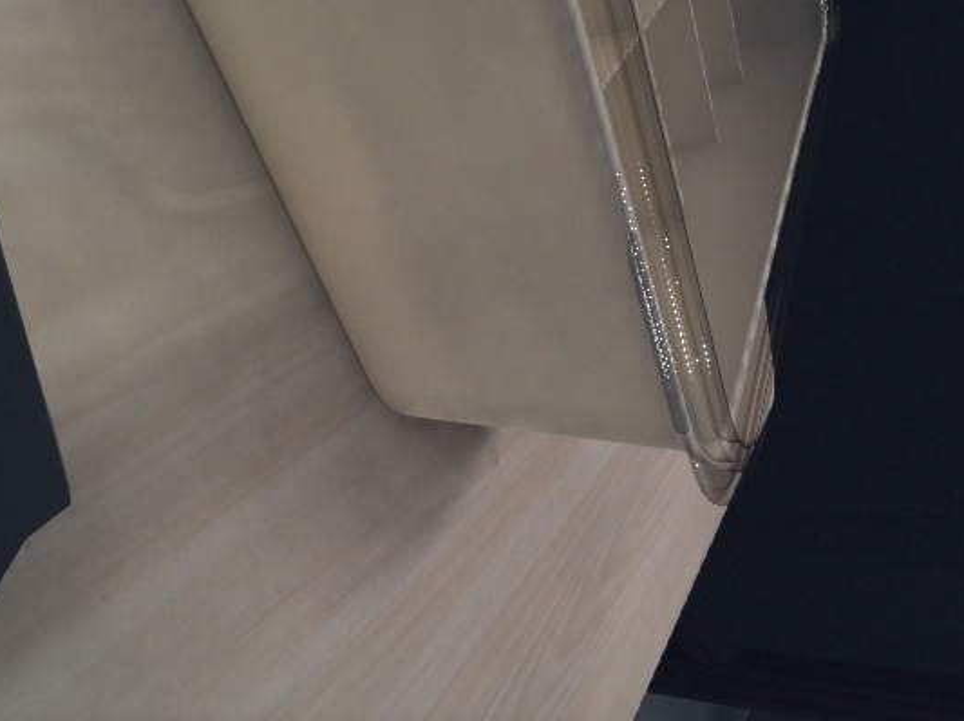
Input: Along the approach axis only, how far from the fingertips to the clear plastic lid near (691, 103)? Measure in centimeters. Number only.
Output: 13.1
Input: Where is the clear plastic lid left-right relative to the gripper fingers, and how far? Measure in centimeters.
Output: right 3.1
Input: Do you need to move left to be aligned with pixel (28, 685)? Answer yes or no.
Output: yes
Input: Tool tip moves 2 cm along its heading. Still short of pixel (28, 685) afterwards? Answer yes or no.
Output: yes
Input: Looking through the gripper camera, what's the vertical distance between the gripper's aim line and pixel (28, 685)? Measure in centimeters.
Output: down 7.8
